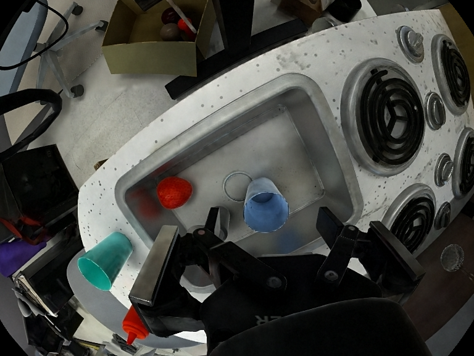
the hob knob located at (445, 170) separation from fingertips - 28 cm.
lateral gap from the fingertips to the red rounded fruit - Left 11 cm.
L/R offset from the fingertips to the surface at (329, 168) - Right 8 cm.
pre-approach TCP alignment for the surface at (299, 245) - Right 4 cm, down 6 cm.
distance from fingertips to the blue cup located at (260, 203) - 9 cm.
